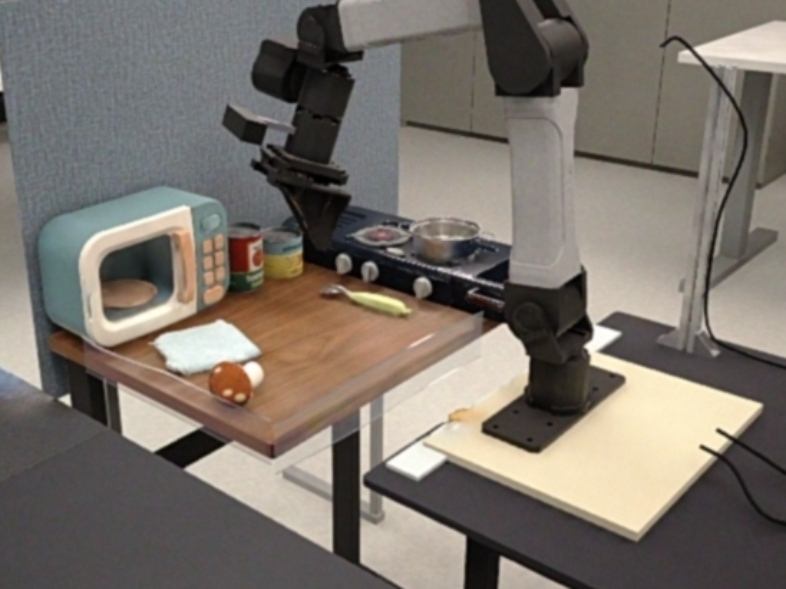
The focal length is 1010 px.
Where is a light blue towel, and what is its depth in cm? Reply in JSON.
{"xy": [194, 353], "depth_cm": 120.9}
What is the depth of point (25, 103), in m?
1.20
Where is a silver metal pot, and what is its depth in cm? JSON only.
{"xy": [433, 234], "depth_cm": 145.1}
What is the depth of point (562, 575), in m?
0.85
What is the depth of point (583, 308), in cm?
106.0
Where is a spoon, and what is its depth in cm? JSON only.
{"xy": [365, 300], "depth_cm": 134.9}
